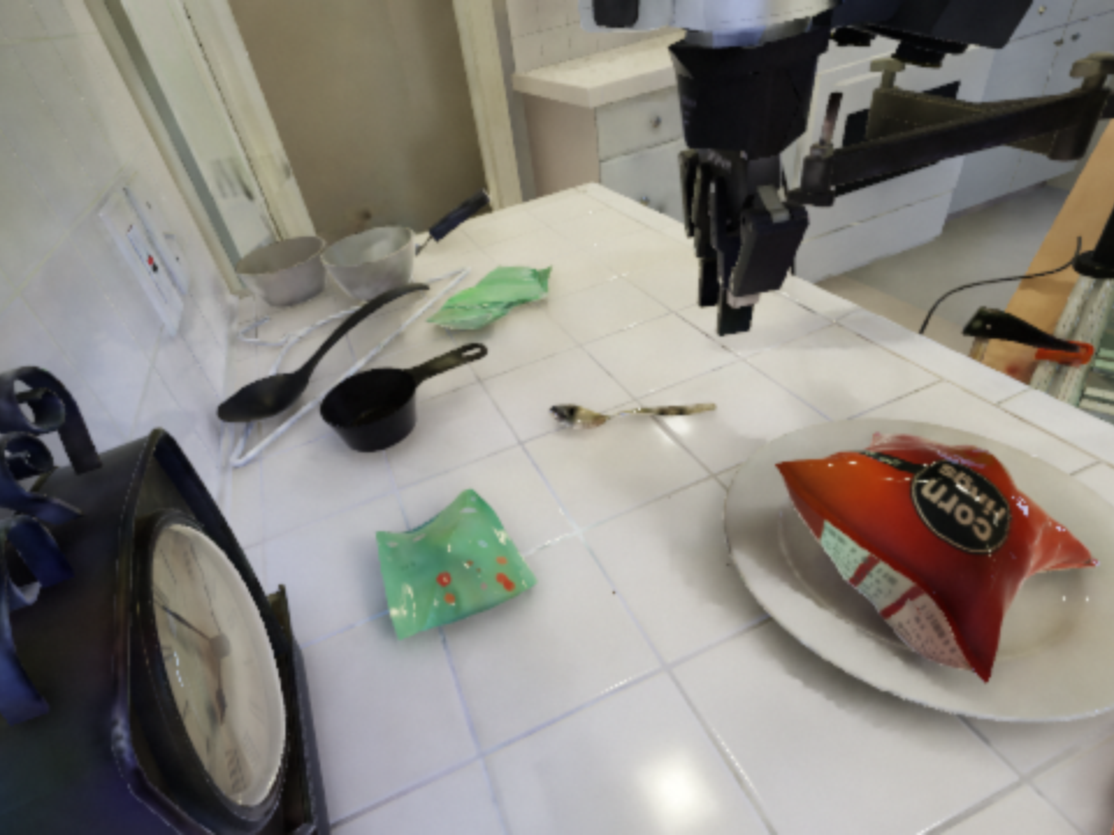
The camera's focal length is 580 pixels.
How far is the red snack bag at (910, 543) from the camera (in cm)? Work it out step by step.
Real size ≈ 9.5 cm
Opposite edges: (861, 593), (995, 459)
Apparent size = sqrt((995 - 861)^2 + (593 - 459)^2) = 190 px
Distance from the camera = focal length * real size / apparent size = 580 * 9.5 / 190 = 29.0 cm
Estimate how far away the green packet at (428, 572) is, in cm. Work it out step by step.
Real size ≈ 8.9 cm
Opposite edges: (385, 593), (508, 535)
Apparent size = sqrt((508 - 385)^2 + (593 - 535)^2) = 136 px
Distance from the camera = focal length * real size / apparent size = 580 * 8.9 / 136 = 38.0 cm
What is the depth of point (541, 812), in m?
0.284
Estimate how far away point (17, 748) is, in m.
0.157
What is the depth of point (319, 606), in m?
0.406
